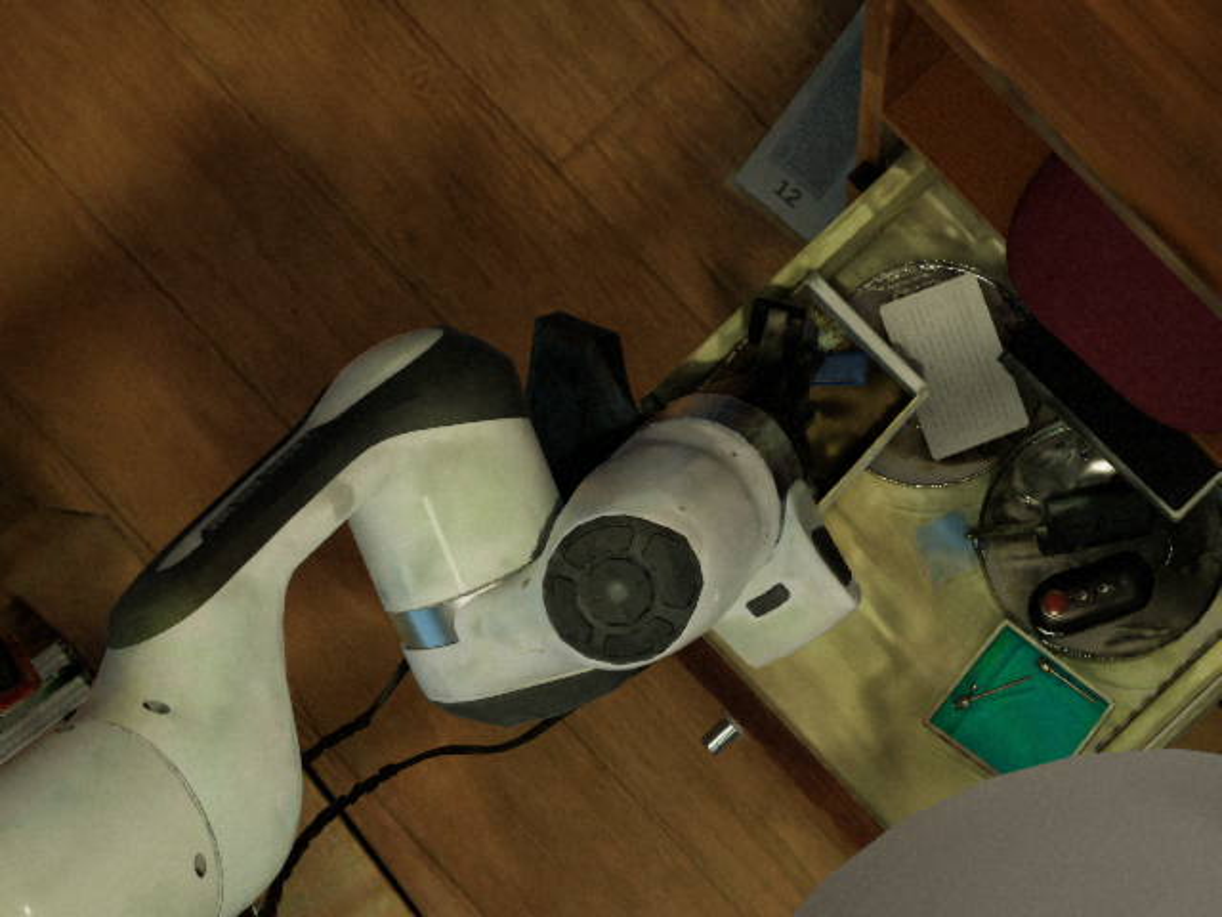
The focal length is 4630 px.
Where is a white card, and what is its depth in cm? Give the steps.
Location: (938, 333)
Edge pixels: (925, 288), (982, 443)
Size in the image = √((982 − 925)² + (443 − 288)²) = 165 px
Actual size ≈ 8.6 cm
Depth = focal length × actual size ÷ size in the image = 4630 × 8.6 ÷ 165 = 241.3 cm
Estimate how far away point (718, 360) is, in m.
2.35
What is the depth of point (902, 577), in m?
2.40
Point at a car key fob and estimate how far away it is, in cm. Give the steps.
Location: (1062, 616)
Edge pixels: (1091, 561), (1118, 620)
Size in the image = √((1118 − 1091)² + (620 − 561)²) = 65 px
Actual size ≈ 3.3 cm
Depth = focal length × actual size ÷ size in the image = 4630 × 3.3 ÷ 65 = 235.1 cm
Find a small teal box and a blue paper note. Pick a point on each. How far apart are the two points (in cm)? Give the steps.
Small teal box: pixel (1051, 734), depth ≈ 238.3 cm
Blue paper note: pixel (934, 535), depth ≈ 240.2 cm
Difference across the image ≈ 11.7 cm
Depth difference = 240.2 − 238.3 = 1.9 cm
Distance = √(difference across the image² + depth difference²) = √(11.7² + 1.9²) = 11.9 cm
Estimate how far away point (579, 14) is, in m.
3.46
